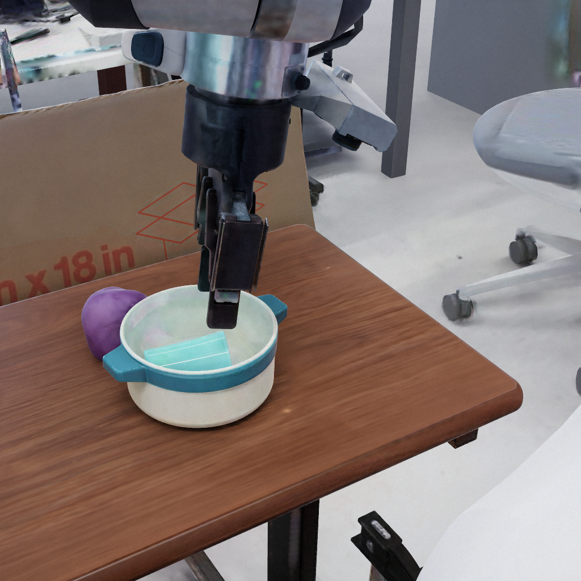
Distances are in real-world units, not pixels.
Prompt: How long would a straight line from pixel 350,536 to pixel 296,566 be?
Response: 52.2 centimetres

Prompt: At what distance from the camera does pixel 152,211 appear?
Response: 94.6 centimetres

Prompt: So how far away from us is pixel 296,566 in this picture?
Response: 114.1 centimetres

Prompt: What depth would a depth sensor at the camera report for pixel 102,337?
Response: 76.2 centimetres

